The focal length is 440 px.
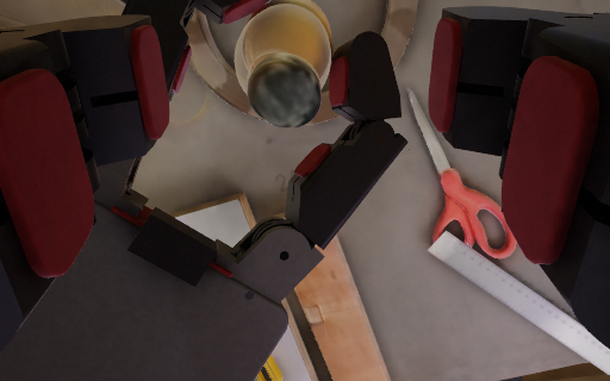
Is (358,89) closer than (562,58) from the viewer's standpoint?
No

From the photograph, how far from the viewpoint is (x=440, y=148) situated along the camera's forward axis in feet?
1.320

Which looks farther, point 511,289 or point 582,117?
point 511,289

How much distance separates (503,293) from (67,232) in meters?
0.444

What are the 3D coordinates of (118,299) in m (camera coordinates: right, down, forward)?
(-0.106, 0.062, 0.247)

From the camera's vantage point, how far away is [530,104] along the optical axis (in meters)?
0.080

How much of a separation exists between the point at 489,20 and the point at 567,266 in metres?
0.075

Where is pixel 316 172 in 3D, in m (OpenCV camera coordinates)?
(0.007, -0.011, 0.269)

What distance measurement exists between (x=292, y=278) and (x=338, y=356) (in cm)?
24.6

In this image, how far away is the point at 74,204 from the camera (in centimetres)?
8.4

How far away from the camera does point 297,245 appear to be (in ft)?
0.887

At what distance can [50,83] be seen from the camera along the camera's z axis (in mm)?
78

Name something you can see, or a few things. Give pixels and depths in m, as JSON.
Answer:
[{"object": "red handled scissors", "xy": [455, 193], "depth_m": 0.411}, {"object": "steel ruler", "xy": [490, 281], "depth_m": 0.436}]

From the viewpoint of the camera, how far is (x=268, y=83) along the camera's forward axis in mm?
190

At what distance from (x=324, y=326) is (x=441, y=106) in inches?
14.66

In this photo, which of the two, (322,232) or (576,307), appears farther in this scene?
(322,232)

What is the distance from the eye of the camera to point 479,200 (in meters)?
0.410

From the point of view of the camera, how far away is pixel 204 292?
0.847ft
